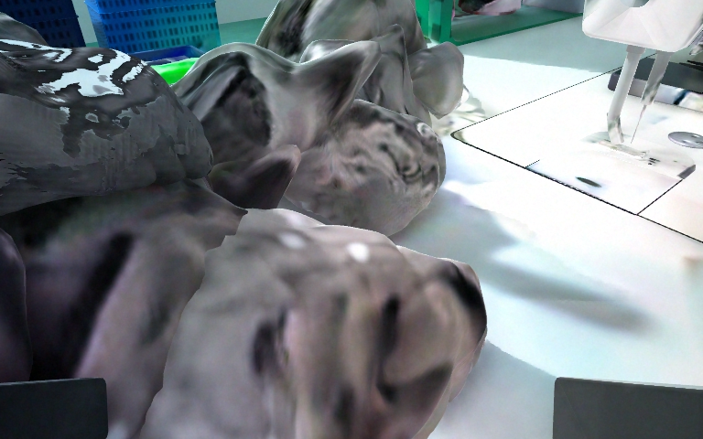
At what distance from the camera does the point at (5,280) appear, in millimeters?
Answer:
85 millimeters.
Judging from the image, how far is the point at (378,401) from the point at (183,101), in millimeters?
Answer:
150 millimeters.
Looking at this photo, what's the depth of the point at (646,406), in millimeters?
Answer:
63 millimeters.
what depth is the point at (359,259) at
[millimeters]
Answer:
126 millimeters.
How much further from the camera does the point at (546,19) appear to be than the point at (378,401), in millimeters?
Answer:
482 millimeters.
distance camera the point at (114,266)
[millimeters]
Answer:
106 millimeters.
Estimate the distance between the camera and the point at (183,101). [millimeters]
Answer:
198 millimeters.
